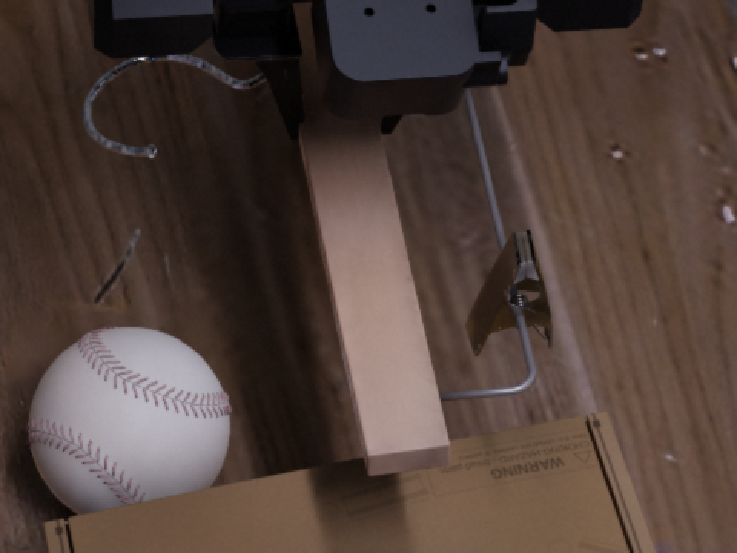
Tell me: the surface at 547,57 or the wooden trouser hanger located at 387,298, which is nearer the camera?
wooden trouser hanger located at 387,298
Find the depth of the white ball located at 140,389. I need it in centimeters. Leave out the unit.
122
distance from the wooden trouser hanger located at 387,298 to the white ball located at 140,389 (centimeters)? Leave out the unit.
11
